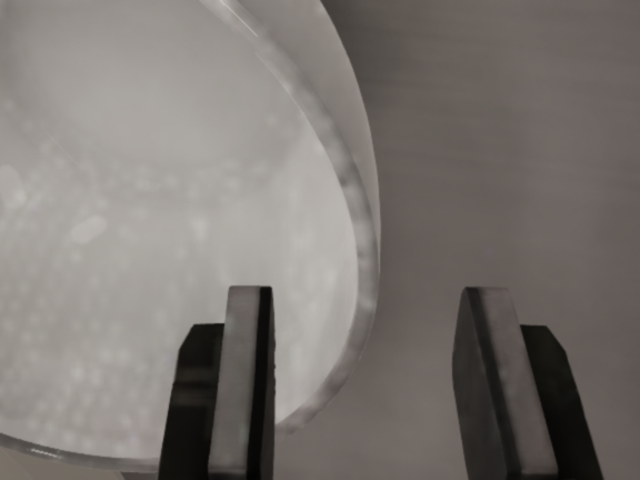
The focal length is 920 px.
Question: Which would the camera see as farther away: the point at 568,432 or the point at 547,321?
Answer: point at 547,321

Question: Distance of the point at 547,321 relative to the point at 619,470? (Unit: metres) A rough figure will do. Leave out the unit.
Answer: 0.07

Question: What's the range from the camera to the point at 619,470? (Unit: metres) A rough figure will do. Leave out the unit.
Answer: 0.28

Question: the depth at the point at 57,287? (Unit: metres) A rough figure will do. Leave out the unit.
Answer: 0.23

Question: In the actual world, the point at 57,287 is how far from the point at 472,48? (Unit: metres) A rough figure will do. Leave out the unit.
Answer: 0.11

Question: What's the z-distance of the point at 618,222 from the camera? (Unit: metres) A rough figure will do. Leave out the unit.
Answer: 0.23

